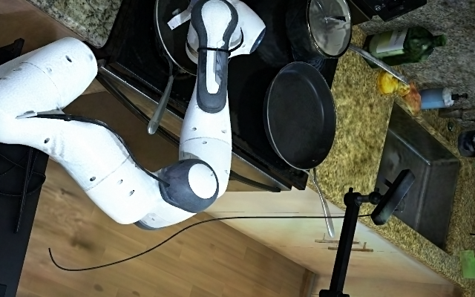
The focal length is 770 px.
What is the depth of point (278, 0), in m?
2.260
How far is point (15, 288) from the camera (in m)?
1.784
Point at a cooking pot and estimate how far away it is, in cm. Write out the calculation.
Pixel: (295, 24)
Edges: (288, 1), (319, 59)
Apparent span = √((319 - 288)² + (59 - 1)²) = 66 px
True span ≈ 18.8 cm
Depth = focal length × true span / apparent span = 770 × 18.8 / 66 = 219.3 cm
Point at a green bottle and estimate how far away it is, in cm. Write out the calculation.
Pixel: (410, 41)
Edges: (401, 28), (407, 63)
Apparent span = √((407 - 401)² + (63 - 28)²) = 36 px
True span ≈ 11.8 cm
Depth = focal length × true span / apparent span = 770 × 11.8 / 36 = 252.4 cm
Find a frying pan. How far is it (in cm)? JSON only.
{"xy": [292, 93], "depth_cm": 225.8}
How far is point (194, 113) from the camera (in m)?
1.581
